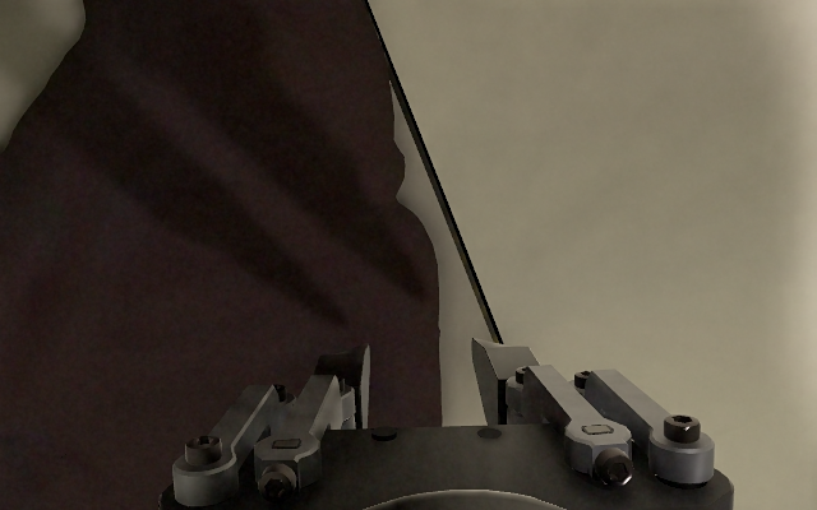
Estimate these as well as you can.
Tell me how far the end effector's fingertips are from the spot at x=555, y=236. Answer in centimetres. Roughly is fine. Spell it out. six centimetres
How far do the fingertips need to slide left or right to match up with the spot at x=70, y=352, in centimetres? Roughly is fine. Spell it out. eleven centimetres to the left
Fingertips to the spot at x=798, y=362: how far, in centimetres? Roughly is fine. Spell it out. thirteen centimetres
What depth does the camera see the spot at x=70, y=352 at, in centimetres? Roughly is fine. Spell it out. twenty-four centimetres
